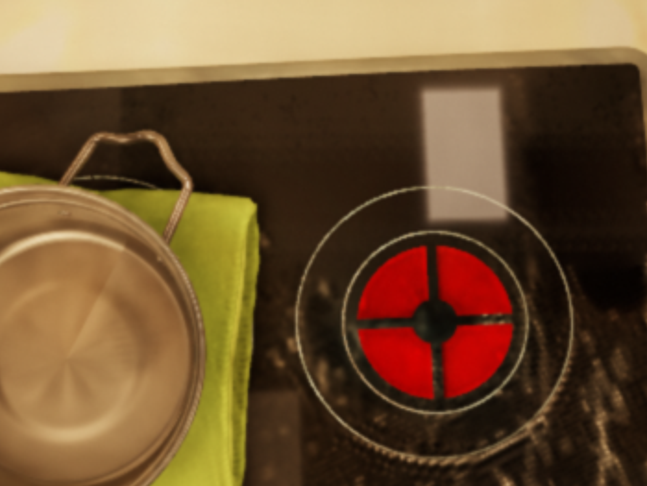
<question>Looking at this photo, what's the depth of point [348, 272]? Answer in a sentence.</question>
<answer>From the viewpoint of this photo, point [348, 272] is 25.2 cm away.</answer>
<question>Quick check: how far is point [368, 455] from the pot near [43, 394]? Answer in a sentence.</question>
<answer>The Euclidean distance from point [368, 455] to the pot near [43, 394] measures 10.5 cm.</answer>
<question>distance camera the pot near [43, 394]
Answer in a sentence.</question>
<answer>Judging by eye, the pot near [43, 394] is 23.7 cm from the camera.</answer>
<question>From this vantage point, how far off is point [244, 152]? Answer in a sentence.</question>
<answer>The depth of point [244, 152] is 26.1 cm.</answer>
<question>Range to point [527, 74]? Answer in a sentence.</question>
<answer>From the lens, point [527, 74] is about 26.1 cm away.</answer>
